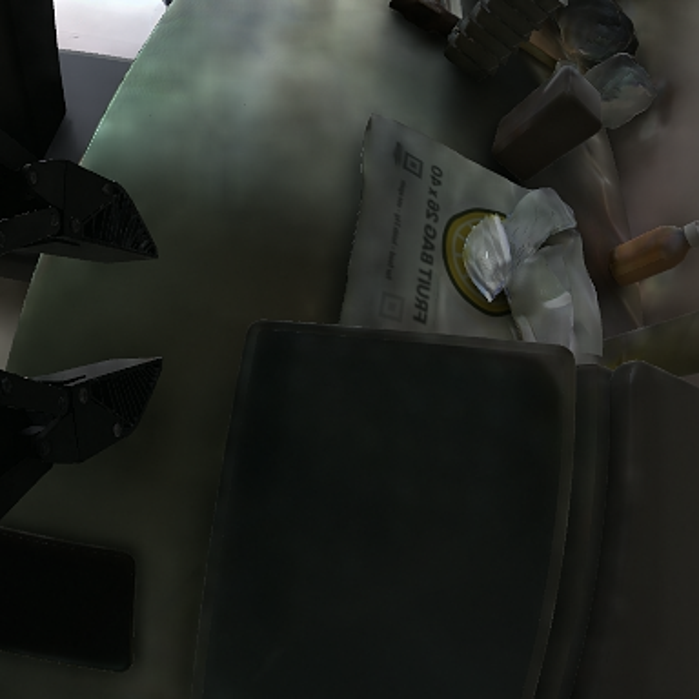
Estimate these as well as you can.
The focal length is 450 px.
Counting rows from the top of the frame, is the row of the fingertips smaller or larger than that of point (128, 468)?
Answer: Smaller
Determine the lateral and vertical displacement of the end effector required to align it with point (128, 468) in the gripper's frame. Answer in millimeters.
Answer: 32 millimeters left, 85 millimeters down
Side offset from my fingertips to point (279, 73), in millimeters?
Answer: 36 millimeters right
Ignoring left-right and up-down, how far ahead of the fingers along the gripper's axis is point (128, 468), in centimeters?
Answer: 4.0 centimeters
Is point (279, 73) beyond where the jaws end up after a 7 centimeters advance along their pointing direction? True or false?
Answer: True
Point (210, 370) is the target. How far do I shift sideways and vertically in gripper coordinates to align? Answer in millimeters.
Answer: 10 millimeters right, 32 millimeters down
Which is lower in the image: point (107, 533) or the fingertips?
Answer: Point (107, 533)
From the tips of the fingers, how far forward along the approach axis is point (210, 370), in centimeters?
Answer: 7.7 centimeters
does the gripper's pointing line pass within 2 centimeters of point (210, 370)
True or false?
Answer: False
